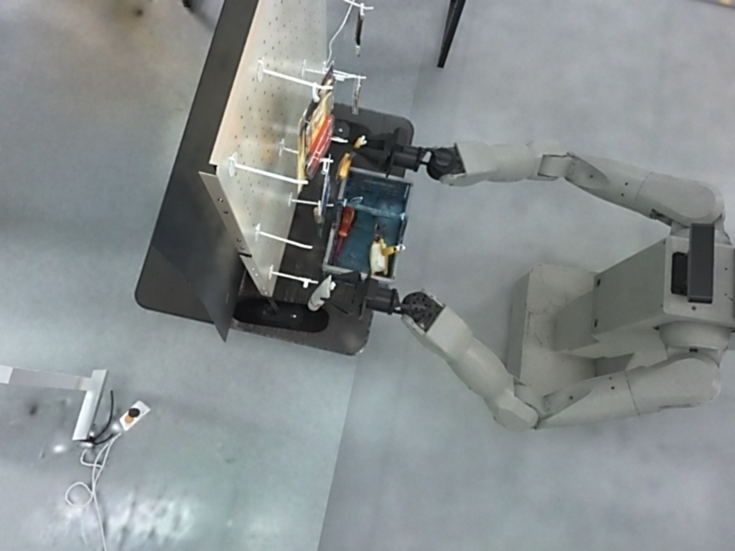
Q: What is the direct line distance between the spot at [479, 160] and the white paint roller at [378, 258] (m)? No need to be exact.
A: About 0.4 m apart.
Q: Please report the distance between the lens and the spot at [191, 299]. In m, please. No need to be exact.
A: 1.8 m or so.
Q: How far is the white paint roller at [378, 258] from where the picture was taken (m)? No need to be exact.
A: I'd say 1.8 m.
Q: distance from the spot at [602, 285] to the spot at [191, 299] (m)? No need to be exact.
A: It's about 1.2 m.
